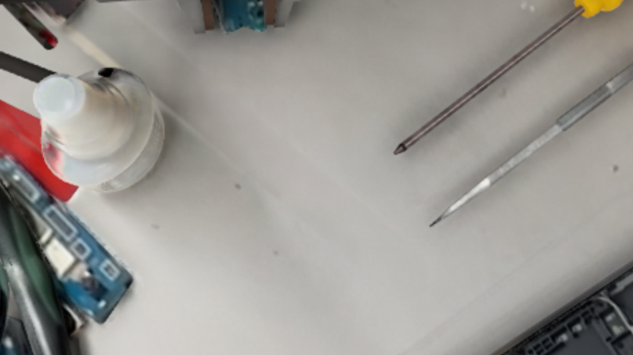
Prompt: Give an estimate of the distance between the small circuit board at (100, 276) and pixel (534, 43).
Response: 169 mm

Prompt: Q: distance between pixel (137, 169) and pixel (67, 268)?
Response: 48 mm

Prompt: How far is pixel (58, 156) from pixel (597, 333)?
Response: 191 mm

